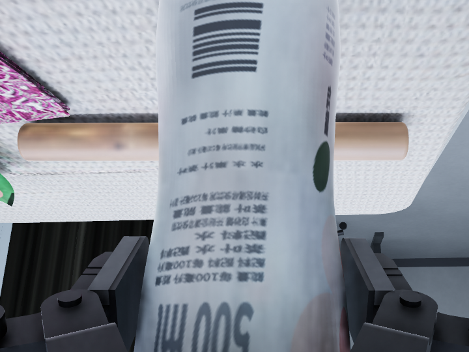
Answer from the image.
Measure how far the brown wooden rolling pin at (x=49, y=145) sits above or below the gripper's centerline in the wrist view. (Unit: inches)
up by 0.3 in
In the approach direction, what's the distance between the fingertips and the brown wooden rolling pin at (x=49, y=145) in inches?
6.3 in
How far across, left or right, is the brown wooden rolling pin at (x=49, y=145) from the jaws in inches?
left by 4.8 in
